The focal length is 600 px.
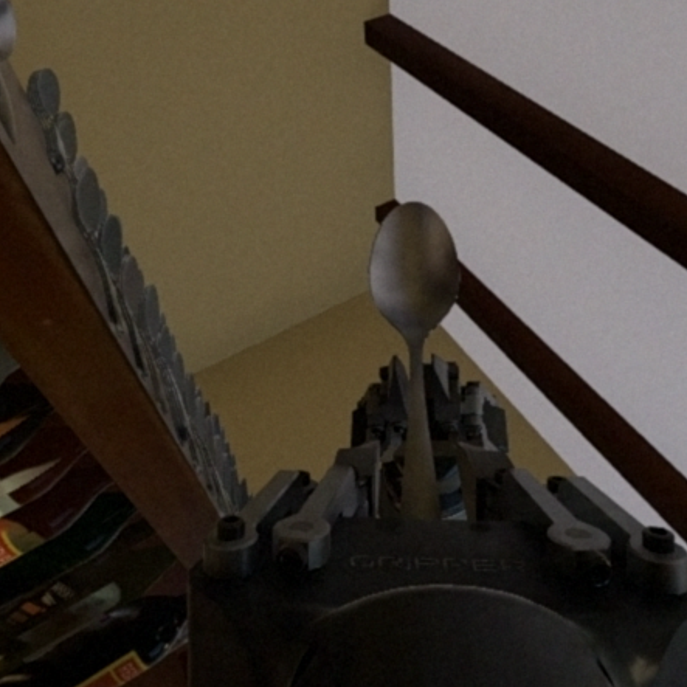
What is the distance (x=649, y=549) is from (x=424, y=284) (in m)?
0.195

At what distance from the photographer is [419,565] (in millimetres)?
118

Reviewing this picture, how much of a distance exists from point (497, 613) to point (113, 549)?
0.774 meters

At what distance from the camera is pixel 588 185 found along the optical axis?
6.320ft

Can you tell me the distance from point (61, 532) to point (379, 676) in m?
0.711

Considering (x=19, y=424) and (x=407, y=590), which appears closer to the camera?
(x=407, y=590)

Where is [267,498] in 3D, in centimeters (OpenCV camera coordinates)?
(-1.6, 3.2, 13.4)

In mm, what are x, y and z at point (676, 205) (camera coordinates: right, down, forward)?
(1013, -426, 1757)

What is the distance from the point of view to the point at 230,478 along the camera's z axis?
2.968ft

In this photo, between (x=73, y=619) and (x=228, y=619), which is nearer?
(x=228, y=619)

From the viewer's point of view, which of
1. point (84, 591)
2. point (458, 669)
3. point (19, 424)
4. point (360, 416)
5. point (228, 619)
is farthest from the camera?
point (84, 591)

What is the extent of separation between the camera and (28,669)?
2.512 ft

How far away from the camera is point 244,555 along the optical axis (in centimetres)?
11.3

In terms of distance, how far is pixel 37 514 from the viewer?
25.04 inches

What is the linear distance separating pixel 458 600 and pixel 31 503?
655 mm

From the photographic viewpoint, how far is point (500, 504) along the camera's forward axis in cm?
15.6

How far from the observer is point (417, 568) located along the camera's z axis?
0.117 metres
